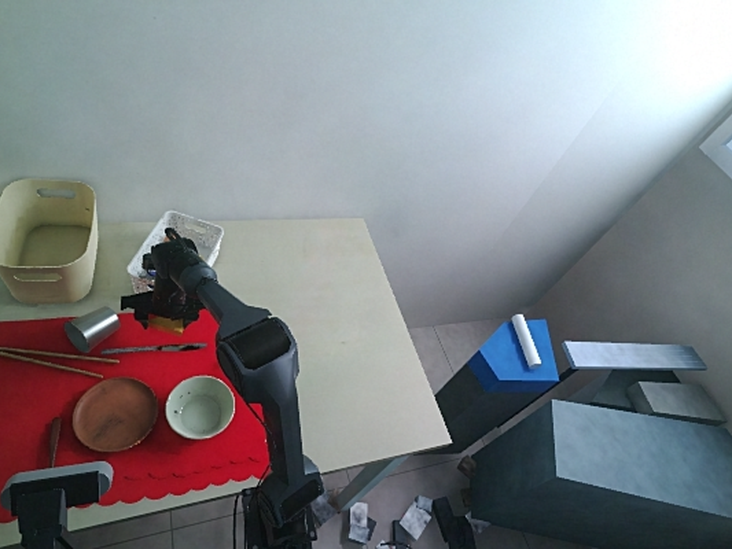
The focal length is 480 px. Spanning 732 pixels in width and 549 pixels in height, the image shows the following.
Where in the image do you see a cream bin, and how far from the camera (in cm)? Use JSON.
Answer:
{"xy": [35, 244], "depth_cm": 108.1}

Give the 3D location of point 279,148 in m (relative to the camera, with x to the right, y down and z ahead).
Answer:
(-0.212, -0.307, 1.163)

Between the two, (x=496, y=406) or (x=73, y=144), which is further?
(x=496, y=406)

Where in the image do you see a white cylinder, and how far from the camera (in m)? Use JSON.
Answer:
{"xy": [536, 361], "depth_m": 1.395}

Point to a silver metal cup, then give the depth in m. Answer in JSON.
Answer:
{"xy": [109, 323], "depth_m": 0.966}

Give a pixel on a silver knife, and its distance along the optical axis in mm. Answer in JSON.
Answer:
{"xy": [111, 350], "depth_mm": 980}

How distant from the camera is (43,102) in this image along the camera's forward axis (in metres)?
0.901

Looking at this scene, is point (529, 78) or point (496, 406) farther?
point (496, 406)

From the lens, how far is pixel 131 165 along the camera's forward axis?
1.072 m

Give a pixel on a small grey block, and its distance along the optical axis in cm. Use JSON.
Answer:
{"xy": [688, 404], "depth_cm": 164.7}

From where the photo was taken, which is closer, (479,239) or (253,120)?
(253,120)

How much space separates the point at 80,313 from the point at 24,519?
70.9 centimetres

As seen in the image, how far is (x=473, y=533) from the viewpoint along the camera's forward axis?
5.694ft

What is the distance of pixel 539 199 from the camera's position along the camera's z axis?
168.1cm

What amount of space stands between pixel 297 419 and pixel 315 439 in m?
0.361

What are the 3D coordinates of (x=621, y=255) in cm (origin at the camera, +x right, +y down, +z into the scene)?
(103.4, -7.5, 197.4)

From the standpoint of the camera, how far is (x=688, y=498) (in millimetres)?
1437

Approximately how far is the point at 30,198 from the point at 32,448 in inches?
21.67

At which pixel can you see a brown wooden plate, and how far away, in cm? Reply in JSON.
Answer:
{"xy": [128, 406], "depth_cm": 92.1}

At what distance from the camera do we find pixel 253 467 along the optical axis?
93.3cm

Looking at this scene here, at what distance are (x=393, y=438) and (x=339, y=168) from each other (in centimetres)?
69.4

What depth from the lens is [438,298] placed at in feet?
6.768

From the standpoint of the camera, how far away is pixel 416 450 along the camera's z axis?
1.059m
